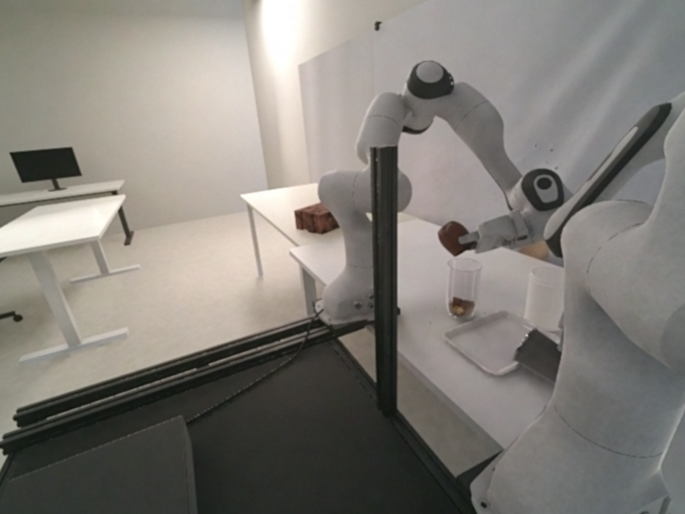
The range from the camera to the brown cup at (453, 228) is 870 mm.
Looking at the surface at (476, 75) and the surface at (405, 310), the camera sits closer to the surface at (405, 310).
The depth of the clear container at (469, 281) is 869 mm.
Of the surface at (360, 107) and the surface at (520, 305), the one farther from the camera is the surface at (360, 107).
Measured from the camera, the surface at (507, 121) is 1287 mm away.
